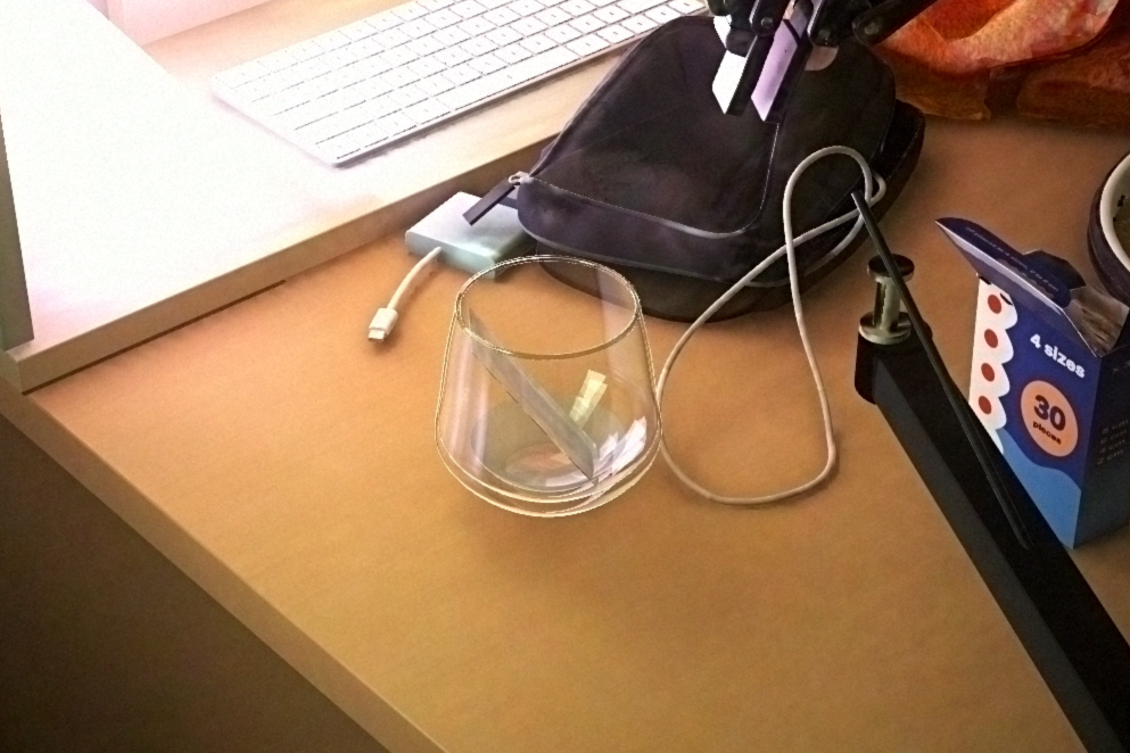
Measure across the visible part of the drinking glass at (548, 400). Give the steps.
True span ≈ 11.5 cm
Edge pixels: (548, 254), (548, 516)
Span in the image = 516 − 254 = 262 px
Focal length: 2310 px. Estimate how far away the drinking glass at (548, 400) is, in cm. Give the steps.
Depth = focal length × true span / span in the image = 2310 × 11.5 / 262 = 101.4 cm
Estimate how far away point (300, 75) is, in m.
1.280
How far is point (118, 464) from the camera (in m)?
1.029
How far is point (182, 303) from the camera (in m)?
1.115
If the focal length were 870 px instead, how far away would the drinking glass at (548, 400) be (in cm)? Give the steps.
Depth = focal length × true span / span in the image = 870 × 11.5 / 262 = 38.2 cm
